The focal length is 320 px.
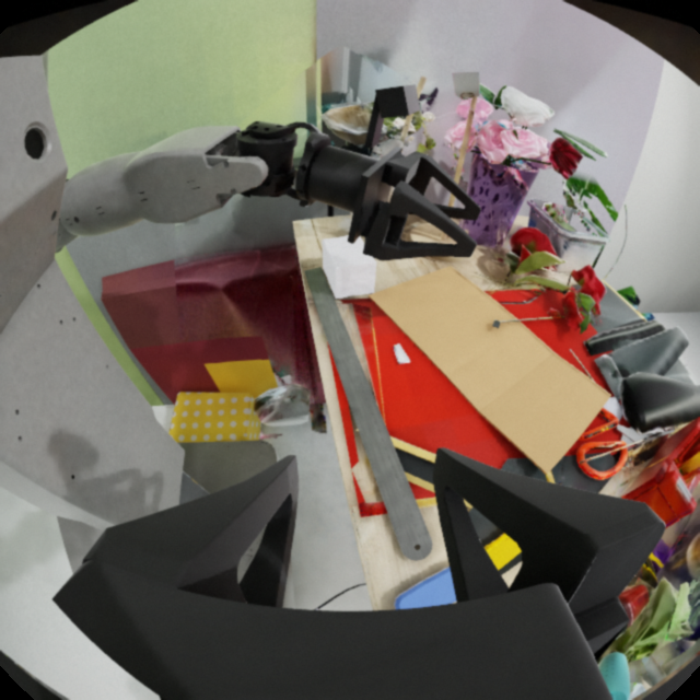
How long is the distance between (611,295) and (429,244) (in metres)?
0.521

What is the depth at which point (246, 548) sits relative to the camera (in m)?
0.054

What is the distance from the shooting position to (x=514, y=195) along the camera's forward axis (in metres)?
0.470

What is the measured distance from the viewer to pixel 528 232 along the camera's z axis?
0.497 meters

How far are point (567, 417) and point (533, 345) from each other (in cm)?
12.2

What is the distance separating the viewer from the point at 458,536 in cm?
8.2

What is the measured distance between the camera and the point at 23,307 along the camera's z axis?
17.1 centimetres

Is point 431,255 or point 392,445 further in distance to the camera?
point 392,445

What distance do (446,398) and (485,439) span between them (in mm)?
62

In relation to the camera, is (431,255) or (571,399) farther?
(571,399)

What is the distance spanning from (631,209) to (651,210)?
0.183 m

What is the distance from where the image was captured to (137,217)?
1.022 ft

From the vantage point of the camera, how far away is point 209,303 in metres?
0.752

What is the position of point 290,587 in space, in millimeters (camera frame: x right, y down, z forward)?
(-157, 627, 687)

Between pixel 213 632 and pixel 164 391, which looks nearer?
pixel 213 632

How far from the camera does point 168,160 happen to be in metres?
0.245

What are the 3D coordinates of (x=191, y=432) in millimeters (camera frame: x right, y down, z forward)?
(-507, 265, 935)
